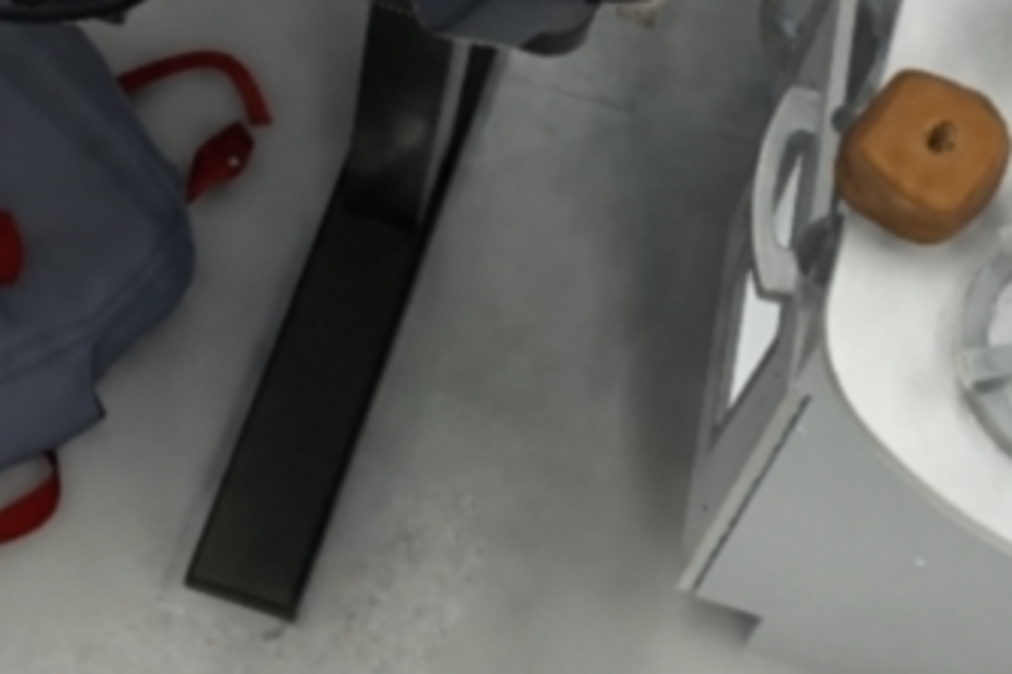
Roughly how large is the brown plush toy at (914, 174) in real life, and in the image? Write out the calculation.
Actual span ≈ 7.4 cm
Opposite edges: (883, 229), (965, 88)
Apparent span = √((965 - 883)² + (229 - 88)²) = 163 px
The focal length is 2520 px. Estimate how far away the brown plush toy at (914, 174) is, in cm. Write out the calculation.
Depth = focal length · actual span / apparent span = 2520 · 7.4 / 163 = 114.4 cm
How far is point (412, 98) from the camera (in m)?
1.452
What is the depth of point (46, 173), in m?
1.544
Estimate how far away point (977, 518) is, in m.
1.110
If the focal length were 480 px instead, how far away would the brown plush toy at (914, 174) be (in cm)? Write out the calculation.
Depth = focal length · actual span / apparent span = 480 · 7.4 / 163 = 21.8 cm
